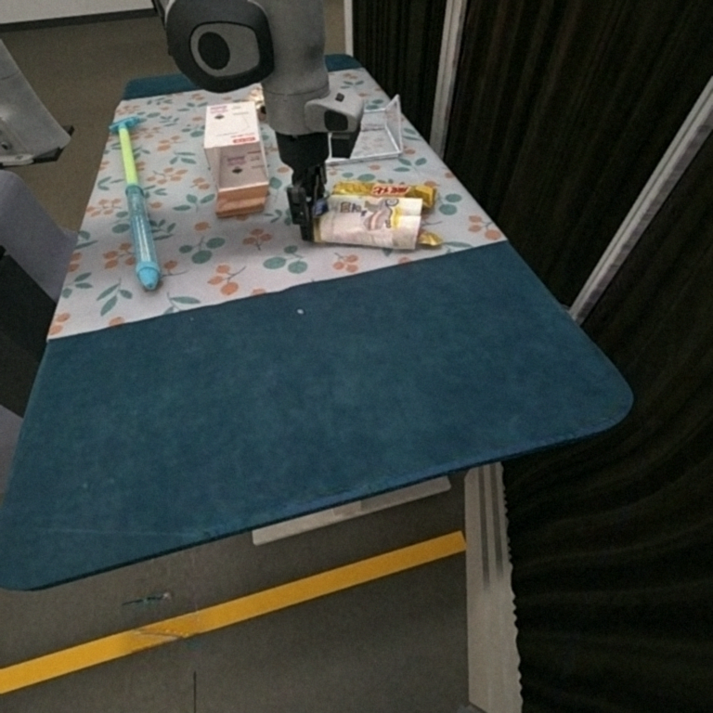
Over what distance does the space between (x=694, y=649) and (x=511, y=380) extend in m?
0.274

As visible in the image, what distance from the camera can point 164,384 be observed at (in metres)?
0.469

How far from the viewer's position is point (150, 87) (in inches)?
43.42

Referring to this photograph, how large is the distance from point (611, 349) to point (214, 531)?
0.520m

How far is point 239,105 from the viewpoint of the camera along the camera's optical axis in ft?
2.580

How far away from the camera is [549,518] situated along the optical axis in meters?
0.585

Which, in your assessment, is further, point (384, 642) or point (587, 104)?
point (384, 642)

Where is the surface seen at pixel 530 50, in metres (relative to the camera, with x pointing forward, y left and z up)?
(0.714, -0.335, 0.588)

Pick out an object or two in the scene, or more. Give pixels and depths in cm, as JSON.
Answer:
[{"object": "white paper roll pack", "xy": [397, 226], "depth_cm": 58.4}, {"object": "desk lamp carton", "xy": [234, 184], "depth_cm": 75.2}]

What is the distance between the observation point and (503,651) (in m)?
0.655

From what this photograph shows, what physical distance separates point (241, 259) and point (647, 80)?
797mm

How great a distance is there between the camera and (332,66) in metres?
1.160

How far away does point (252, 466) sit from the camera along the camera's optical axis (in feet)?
1.317

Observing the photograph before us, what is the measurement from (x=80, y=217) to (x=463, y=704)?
100.48 inches

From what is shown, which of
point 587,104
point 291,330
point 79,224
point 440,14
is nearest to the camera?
point 291,330

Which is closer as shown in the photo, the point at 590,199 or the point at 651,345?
the point at 651,345

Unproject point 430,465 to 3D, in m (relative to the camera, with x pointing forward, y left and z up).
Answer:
(0.395, -0.079, -0.116)

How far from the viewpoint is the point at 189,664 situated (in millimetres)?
858
